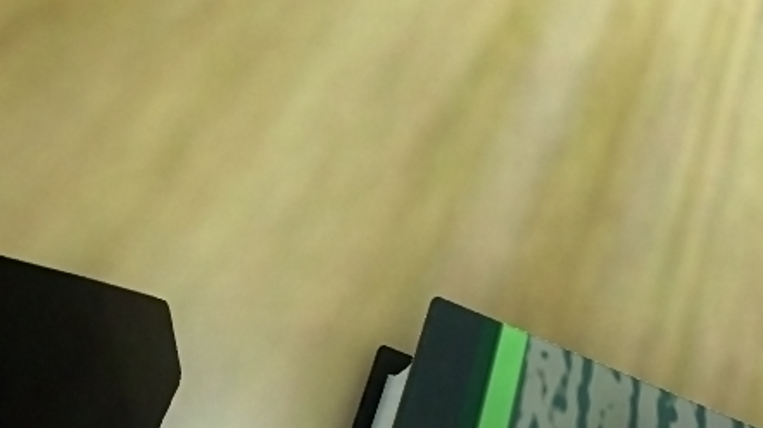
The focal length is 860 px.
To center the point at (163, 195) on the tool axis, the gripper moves 0.057 m to the left and 0.011 m down.
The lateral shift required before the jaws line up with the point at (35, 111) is 0.079 m to the left.
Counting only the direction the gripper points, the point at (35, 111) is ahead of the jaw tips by 0.057 m.
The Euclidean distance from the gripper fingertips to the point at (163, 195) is 0.078 m.
